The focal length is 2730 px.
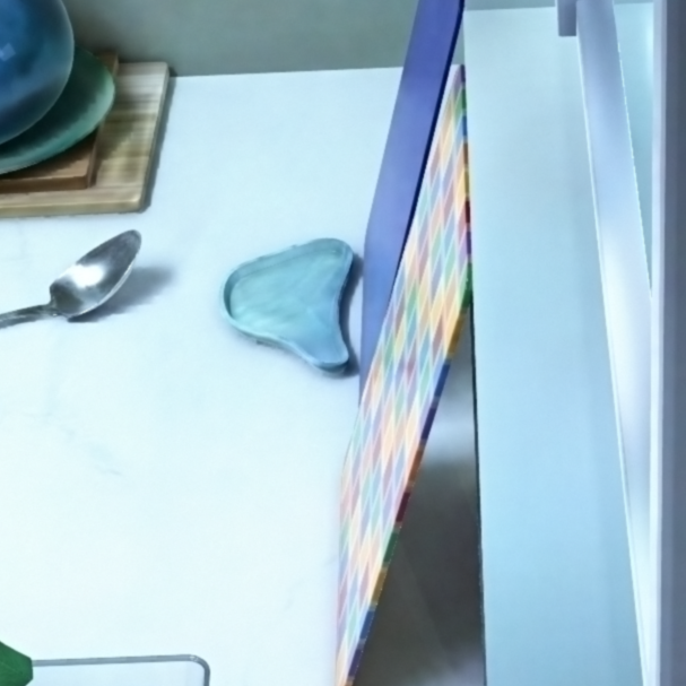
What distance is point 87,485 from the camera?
5.697 feet

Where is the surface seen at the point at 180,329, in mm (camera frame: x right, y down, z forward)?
(-111, -9, 1870)

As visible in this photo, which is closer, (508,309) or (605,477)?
(605,477)

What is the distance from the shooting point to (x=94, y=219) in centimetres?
198.9

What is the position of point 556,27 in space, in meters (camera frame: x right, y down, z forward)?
(0.117, -0.173, 1.496)

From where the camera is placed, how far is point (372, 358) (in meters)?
1.746

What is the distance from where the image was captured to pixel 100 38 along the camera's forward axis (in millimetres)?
2137

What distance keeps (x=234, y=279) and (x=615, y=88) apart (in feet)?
1.818

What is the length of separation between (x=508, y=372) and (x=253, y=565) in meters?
0.457

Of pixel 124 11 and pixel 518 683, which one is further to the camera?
pixel 124 11

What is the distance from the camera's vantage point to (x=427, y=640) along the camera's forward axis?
5.245 ft

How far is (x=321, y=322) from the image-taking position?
1.856 metres

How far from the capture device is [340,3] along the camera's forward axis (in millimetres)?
2115

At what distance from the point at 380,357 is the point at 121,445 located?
0.213 m

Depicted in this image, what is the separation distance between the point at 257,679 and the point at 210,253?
1.470ft

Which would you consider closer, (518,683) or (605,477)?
(518,683)

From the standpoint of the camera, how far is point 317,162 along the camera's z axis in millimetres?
2035

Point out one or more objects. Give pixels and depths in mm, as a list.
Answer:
- colorful checkered cutting board (381, 418): 1589 mm
- wooden board (131, 112): 2084 mm
- silver spoon (84, 289): 1908 mm
